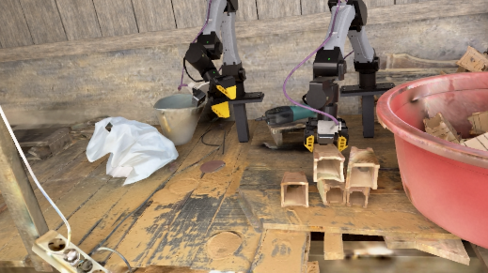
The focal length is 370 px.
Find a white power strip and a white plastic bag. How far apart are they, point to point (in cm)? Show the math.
White power strip: pixel (80, 262), depth ≈ 96.1 cm
White plastic bag: pixel (128, 149), depth ≈ 145.0 cm
Offset in the image plane ≈ 26.7 cm
Depth offset = 145.0 − 96.1 = 48.9 cm
Straight-line distance = √(offset in the image plane² + depth offset²) = √(26.7² + 48.9²) = 55.7 cm
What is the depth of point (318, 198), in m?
1.12
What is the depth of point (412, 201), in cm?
103.6
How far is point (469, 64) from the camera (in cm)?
146.5
